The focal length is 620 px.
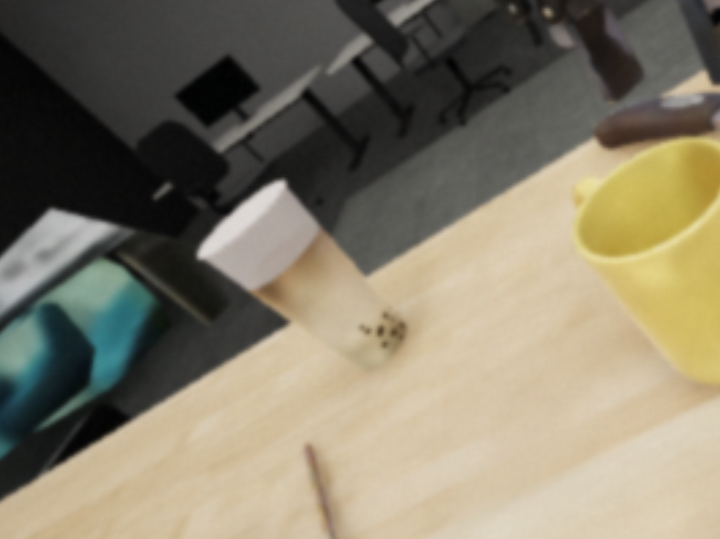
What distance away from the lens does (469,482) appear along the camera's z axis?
1.241 ft

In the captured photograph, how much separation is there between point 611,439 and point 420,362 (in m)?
0.215

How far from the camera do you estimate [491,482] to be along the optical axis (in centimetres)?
36.4

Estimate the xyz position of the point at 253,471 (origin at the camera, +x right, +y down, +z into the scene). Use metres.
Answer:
(-0.074, 0.166, 0.587)

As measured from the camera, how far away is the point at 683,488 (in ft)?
0.871

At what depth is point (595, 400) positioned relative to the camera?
0.343 metres

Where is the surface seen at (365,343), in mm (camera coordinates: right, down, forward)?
(13, 60, 541)

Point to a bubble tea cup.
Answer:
(299, 283)

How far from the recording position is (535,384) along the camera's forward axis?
15.44 inches

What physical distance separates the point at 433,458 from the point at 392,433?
59 millimetres

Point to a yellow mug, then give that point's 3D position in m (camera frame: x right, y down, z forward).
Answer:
(691,258), at (0.139, -0.003, 0.233)

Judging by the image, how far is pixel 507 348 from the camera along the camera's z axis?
1.443 ft

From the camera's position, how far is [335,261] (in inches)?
20.58

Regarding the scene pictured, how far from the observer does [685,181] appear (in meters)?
0.293
